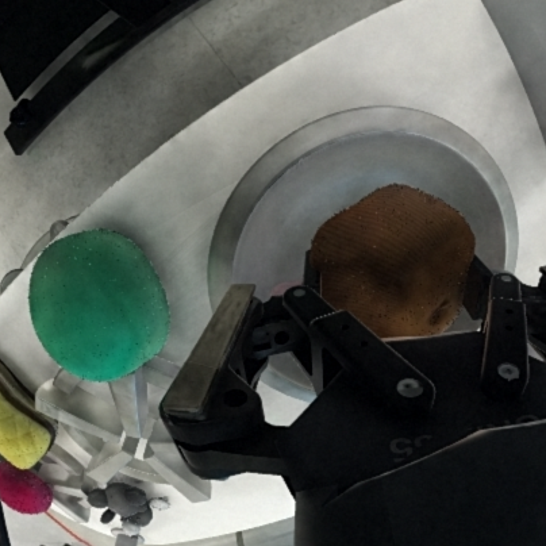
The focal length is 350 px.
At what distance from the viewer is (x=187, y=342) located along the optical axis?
18.7 centimetres

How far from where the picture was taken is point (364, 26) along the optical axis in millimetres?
122

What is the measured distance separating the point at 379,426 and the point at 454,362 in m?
0.030

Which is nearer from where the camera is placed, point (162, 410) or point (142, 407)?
point (162, 410)

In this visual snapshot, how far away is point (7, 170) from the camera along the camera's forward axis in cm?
56.0

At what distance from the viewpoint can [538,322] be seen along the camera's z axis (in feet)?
0.345

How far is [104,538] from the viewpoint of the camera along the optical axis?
1.234m

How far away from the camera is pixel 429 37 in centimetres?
12.3

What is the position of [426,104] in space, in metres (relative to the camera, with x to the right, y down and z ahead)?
(0.072, -0.078, 0.137)

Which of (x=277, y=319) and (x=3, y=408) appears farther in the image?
(x=3, y=408)

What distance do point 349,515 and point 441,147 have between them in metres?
0.149

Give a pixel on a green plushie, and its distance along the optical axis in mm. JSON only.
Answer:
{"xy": [97, 312], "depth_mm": 121}

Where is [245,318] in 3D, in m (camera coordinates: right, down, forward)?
(-0.009, 0.014, 0.108)

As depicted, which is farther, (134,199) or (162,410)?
(134,199)

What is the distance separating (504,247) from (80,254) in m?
0.201

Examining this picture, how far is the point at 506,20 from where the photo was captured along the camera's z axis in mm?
108

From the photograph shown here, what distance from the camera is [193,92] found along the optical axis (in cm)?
52.3

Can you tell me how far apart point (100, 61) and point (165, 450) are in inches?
22.88

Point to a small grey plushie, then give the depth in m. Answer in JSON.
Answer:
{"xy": [131, 504], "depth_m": 0.233}
